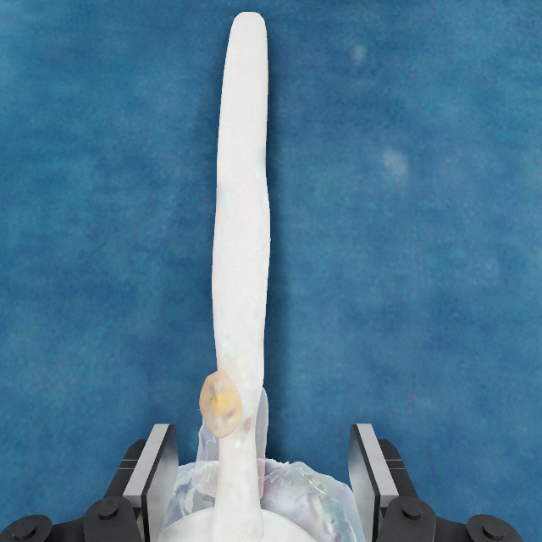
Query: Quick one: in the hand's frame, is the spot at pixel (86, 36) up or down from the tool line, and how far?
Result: Go 16.5 centimeters up.
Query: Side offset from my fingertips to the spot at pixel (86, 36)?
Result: Estimate: 9.7 centimeters left.
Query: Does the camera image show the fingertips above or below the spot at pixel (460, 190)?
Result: In the camera image, the fingertips are below the spot at pixel (460, 190).
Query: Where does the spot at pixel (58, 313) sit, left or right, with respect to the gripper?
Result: Left for the spot at pixel (58, 313).
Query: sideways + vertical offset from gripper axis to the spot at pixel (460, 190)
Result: The gripper should go 9.8 centimeters right and 8.6 centimeters up.
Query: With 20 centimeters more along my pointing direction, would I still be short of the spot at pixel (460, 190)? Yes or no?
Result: No.
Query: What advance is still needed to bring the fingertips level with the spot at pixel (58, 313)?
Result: Roughly 5.5 centimeters.
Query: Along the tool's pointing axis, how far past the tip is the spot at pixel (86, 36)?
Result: Approximately 12.6 centimeters.
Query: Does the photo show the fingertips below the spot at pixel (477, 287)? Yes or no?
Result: Yes.
